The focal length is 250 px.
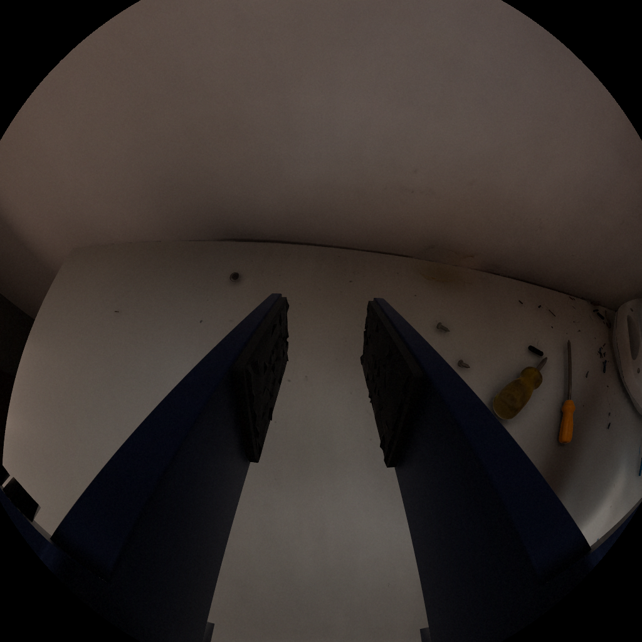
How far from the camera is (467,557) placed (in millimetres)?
16

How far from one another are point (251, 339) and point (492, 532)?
5.2 cm

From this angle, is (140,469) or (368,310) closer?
(140,469)

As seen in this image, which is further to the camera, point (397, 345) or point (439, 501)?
point (397, 345)

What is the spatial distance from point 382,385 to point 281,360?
0.033m

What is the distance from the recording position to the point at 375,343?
7.1cm

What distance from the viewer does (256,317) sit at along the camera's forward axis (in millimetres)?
63

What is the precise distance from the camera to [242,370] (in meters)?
0.041

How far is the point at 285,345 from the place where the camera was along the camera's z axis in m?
0.089

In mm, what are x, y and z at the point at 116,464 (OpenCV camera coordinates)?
(-21, 15, 17)

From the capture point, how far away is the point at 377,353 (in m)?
0.067

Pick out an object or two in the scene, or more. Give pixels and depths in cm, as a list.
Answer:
- stubby dirty yellow screwdriver [503,406]: 17.2 cm

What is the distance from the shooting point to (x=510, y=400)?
0.551 feet

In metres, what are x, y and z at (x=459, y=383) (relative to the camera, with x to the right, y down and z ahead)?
(0.022, 0.010, 0.036)

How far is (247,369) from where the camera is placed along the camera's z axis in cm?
4.2

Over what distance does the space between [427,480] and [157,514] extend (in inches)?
1.46

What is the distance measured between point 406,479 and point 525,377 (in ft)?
0.755

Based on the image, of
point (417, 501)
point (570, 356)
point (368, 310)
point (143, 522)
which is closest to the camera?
point (143, 522)
